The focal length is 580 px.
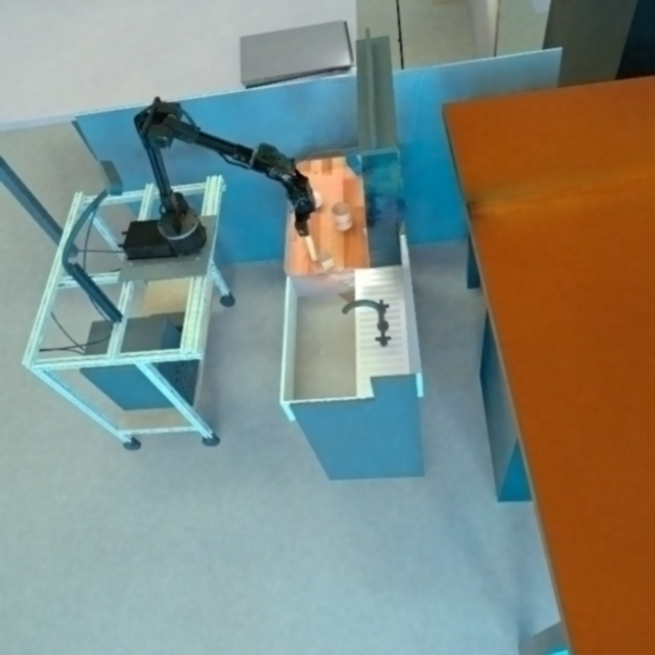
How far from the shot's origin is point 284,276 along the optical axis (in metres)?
2.123

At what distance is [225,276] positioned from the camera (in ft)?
7.115

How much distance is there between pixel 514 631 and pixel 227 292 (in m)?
1.318

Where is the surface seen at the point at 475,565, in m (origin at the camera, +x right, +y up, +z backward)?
(0.386, -0.622, -1.525)

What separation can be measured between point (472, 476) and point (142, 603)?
0.981m

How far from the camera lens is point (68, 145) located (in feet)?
8.982

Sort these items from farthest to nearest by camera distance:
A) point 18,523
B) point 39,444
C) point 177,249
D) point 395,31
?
point 395,31 → point 39,444 → point 18,523 → point 177,249

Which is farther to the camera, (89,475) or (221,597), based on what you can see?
(89,475)

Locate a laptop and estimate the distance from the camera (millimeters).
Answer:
(273, 49), 1631 millimeters

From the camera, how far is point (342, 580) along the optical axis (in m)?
1.559

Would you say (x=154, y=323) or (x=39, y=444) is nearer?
(x=154, y=323)

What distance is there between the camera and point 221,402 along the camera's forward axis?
1898 mm

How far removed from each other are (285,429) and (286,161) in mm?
906

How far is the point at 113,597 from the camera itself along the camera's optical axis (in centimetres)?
163.6

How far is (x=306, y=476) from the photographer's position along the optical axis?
5.655ft

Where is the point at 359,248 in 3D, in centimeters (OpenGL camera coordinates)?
(8.0, 19.6, -144.4)

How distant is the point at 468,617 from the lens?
1.466 m

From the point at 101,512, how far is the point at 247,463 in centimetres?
46.5
